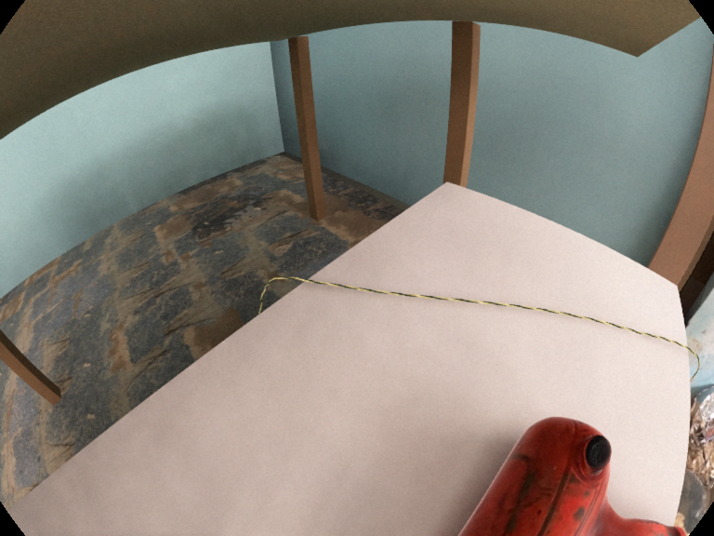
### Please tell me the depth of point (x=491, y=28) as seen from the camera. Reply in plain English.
Looks like 723 mm.

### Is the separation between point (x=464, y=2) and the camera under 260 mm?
No

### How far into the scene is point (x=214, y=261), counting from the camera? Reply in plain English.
Depth: 1252 mm.

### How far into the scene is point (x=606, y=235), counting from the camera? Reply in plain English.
The camera is 767 mm from point (x=606, y=235).

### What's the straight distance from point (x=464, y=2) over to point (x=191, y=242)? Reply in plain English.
Looks like 1528 mm.

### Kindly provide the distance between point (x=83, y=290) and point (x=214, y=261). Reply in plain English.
Around 883 mm.

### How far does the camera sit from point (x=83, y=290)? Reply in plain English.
Point (x=83, y=290) sits about 1125 mm away.

